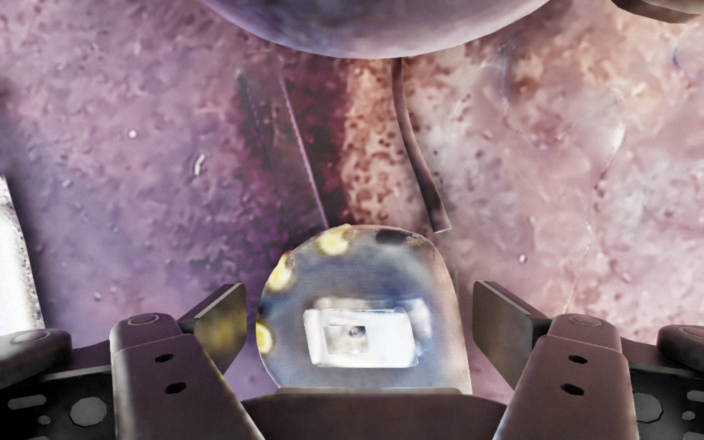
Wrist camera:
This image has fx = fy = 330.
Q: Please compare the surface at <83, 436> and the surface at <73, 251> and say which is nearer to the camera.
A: surface at <83, 436>
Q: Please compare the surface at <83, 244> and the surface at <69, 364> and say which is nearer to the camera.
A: surface at <69, 364>
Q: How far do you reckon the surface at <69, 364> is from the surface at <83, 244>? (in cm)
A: 9.3
